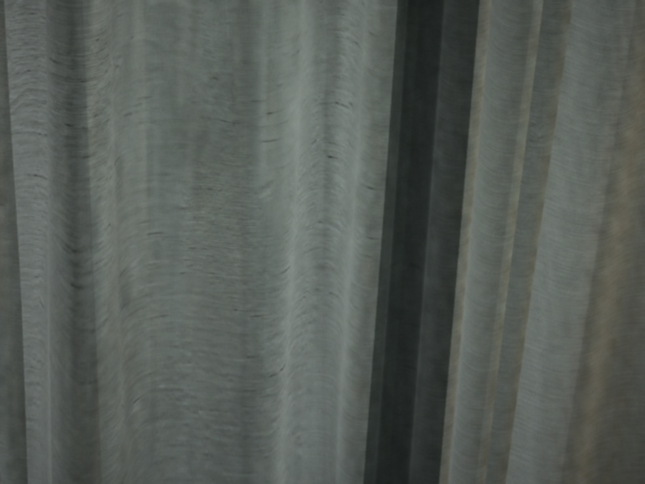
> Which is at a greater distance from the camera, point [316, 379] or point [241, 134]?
Point [316, 379]
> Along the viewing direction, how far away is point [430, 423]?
~7.0 ft
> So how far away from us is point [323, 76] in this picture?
~6.9 ft
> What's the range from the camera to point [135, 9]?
~6.4 ft
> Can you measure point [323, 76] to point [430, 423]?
~1.5 ft
